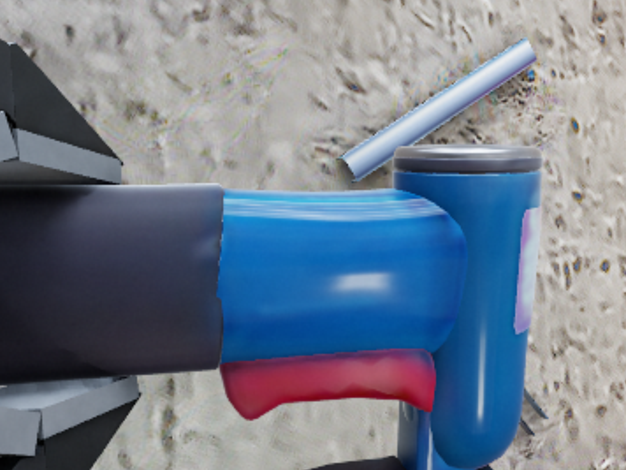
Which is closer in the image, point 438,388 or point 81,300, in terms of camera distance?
point 81,300

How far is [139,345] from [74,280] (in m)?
0.02

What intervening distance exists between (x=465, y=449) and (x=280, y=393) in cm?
5.8

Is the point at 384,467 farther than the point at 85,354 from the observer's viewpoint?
Yes

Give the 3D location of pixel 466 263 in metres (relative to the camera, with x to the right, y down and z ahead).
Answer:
(0.042, 0.008, 0.159)

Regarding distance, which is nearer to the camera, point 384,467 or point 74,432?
point 74,432

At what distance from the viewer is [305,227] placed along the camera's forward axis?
0.15m

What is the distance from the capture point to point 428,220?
0.16 metres

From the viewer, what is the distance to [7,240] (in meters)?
0.14

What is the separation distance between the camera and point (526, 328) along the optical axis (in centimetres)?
17.0

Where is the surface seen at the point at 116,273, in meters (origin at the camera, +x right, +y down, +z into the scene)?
(-0.043, 0.009, 0.147)

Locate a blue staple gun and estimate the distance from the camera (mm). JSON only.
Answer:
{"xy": [29, 291], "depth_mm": 143}

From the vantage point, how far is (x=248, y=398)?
0.16 metres

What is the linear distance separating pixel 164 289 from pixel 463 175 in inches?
3.10

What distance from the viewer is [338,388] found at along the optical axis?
0.544ft

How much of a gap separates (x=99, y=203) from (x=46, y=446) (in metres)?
0.05

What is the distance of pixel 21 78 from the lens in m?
0.13

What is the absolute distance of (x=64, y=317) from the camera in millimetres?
145
